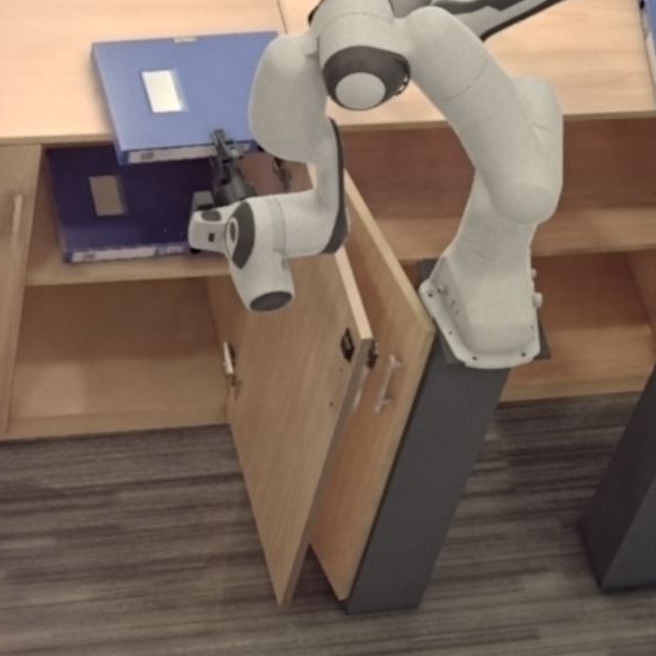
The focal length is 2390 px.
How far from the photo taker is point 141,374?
14.983 feet

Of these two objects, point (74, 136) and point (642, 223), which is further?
point (642, 223)

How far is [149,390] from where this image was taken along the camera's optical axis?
454.7 cm

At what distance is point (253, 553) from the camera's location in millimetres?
4449

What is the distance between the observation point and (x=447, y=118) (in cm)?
340.8

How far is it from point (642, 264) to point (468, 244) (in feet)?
4.285

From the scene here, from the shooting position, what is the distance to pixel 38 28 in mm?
3950

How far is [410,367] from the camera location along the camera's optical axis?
150.13 inches

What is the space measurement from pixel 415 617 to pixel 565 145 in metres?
0.941

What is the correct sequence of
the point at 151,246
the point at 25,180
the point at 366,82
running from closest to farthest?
1. the point at 366,82
2. the point at 25,180
3. the point at 151,246

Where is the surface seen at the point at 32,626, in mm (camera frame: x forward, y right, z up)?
(4276, -529, -535)

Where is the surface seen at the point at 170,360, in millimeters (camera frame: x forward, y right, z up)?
(4599, -303, -63)

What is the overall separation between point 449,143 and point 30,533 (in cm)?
107.1

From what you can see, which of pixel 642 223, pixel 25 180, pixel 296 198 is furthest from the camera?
pixel 642 223

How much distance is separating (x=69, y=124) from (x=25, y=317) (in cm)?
84.5

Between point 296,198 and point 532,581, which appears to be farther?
point 532,581

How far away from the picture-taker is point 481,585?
176.85 inches

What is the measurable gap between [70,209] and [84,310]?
0.461 metres

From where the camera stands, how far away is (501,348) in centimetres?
367.6

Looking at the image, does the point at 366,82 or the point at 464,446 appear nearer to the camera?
the point at 366,82

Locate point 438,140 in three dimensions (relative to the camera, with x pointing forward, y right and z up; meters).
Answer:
(4.512, 0.209, 0.356)

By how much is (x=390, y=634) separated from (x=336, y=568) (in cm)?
17.2

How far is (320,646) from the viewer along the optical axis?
14.281ft
